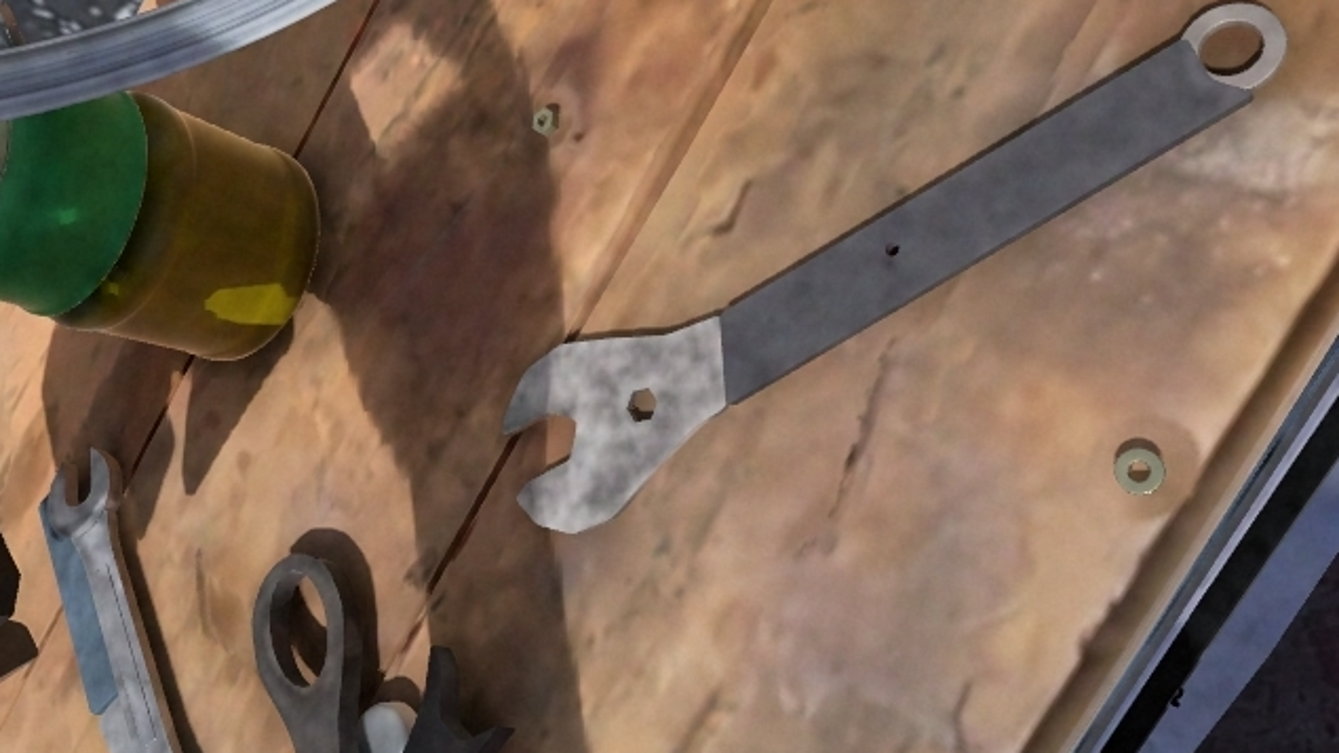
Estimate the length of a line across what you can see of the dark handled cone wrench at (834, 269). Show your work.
Real size: about 17.6 cm
Edge pixels: (573, 441), (1239, 4)
Apparent size = sqrt((1239 - 573)^2 + (441 - 4)^2) = 797 px
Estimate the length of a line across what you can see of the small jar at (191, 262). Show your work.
Real size: about 6.9 cm
Edge pixels: (163, 345), (235, 135)
Apparent size = sqrt((235 - 163)^2 + (345 - 135)^2) = 222 px
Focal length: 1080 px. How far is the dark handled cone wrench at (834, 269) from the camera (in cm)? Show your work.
Distance from the camera = focal length * real size / apparent size = 1080 * 17.6 / 797 = 23.8 cm
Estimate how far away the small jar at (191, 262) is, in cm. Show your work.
Distance from the camera = focal length * real size / apparent size = 1080 * 6.9 / 222 = 33.6 cm
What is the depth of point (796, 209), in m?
0.262
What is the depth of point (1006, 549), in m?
0.219
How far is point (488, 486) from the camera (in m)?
0.297
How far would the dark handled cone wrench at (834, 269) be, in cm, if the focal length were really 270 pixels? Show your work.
Distance from the camera = focal length * real size / apparent size = 270 * 17.6 / 797 = 6.0 cm
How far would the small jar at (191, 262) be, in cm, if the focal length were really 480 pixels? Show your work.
Distance from the camera = focal length * real size / apparent size = 480 * 6.9 / 222 = 14.9 cm
